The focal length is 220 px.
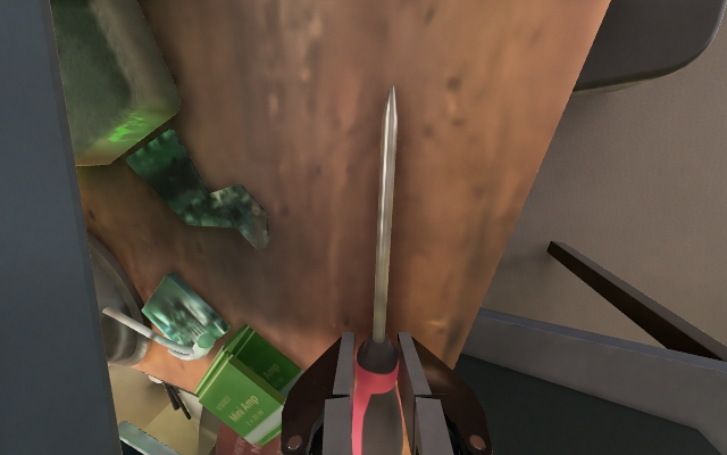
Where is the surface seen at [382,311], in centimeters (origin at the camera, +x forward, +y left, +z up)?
(9.4, -0.8, -3.6)

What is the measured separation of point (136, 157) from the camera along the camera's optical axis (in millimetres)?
132

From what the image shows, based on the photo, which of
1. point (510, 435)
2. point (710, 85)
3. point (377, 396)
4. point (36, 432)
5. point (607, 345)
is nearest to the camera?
point (36, 432)

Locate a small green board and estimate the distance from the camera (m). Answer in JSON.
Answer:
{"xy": [186, 308], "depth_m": 0.161}

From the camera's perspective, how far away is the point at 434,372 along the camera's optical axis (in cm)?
8.6

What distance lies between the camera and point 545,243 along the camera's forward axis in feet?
2.577

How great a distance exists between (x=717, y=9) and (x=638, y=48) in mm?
108

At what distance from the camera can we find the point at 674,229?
681 millimetres

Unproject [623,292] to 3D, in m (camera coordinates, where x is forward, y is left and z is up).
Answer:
(0.496, -0.592, -0.149)

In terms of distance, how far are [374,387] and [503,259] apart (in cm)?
91.9

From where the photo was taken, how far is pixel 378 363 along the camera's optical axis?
97mm

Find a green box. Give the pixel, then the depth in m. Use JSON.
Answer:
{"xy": [231, 380], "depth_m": 0.142}

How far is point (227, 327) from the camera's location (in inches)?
6.38

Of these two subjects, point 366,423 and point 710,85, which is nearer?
point 366,423

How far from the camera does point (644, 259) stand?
0.727m

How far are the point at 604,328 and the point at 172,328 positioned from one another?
50.86 inches

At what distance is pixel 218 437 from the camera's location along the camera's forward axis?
1.302 ft

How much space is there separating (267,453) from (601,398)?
0.554 metres

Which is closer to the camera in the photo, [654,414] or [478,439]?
[478,439]
